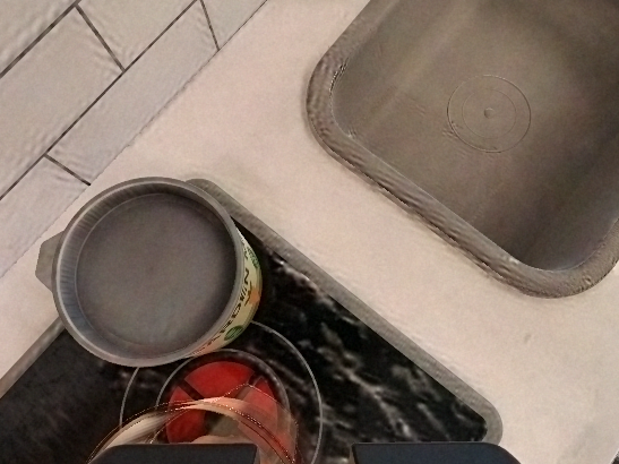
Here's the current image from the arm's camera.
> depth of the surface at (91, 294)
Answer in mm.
The depth is 141mm.
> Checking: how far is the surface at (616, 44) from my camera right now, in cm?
Close to 30.1cm.
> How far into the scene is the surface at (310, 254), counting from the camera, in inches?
I'd estimate 7.7in.
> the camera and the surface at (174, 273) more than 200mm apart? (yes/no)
no
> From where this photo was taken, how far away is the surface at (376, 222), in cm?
Around 20.0cm.
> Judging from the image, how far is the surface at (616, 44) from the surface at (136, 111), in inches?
Straight line: 13.2in.
